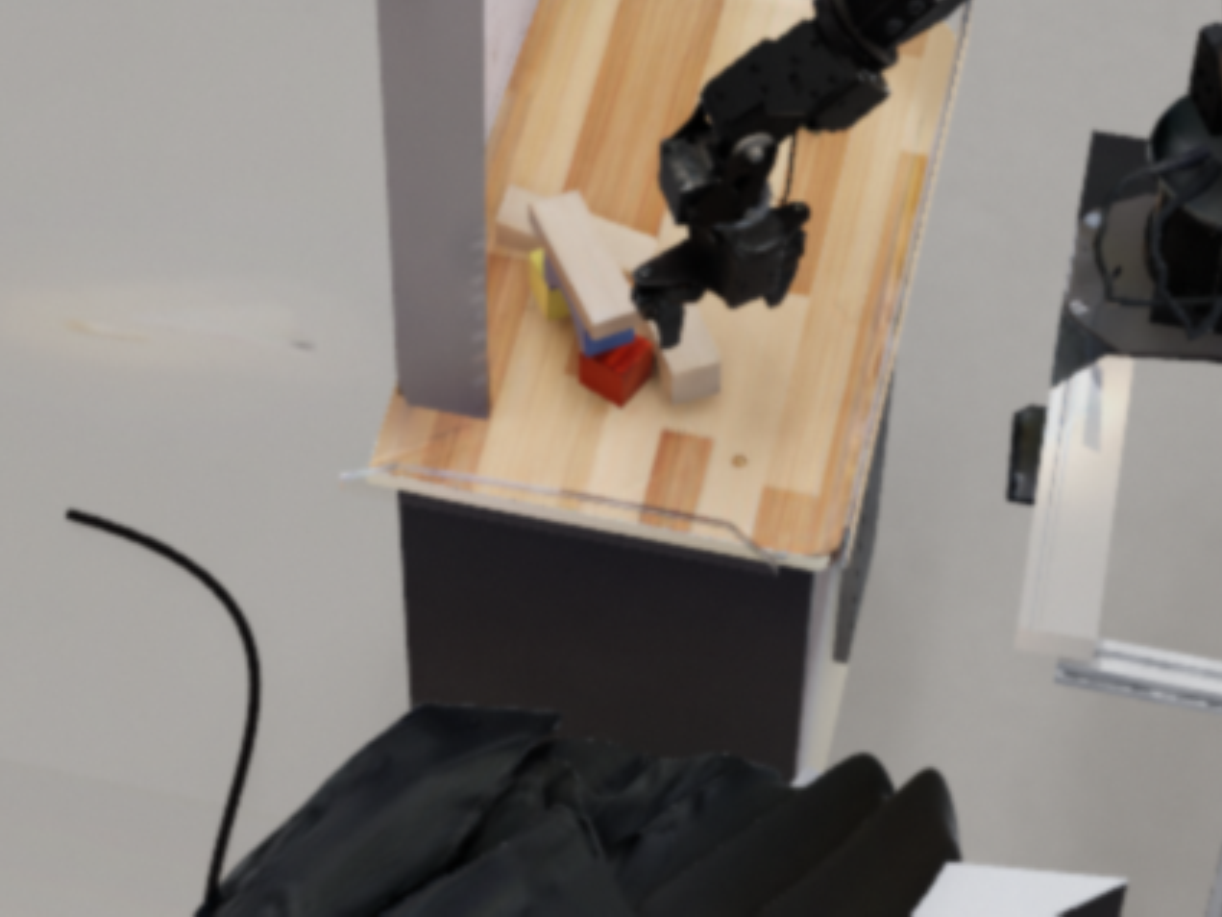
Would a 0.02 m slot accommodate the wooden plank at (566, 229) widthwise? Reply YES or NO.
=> NO
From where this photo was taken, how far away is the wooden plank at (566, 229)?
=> The camera is 2.07 m from the wooden plank at (566, 229).
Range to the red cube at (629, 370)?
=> Estimated at 2.07 m.
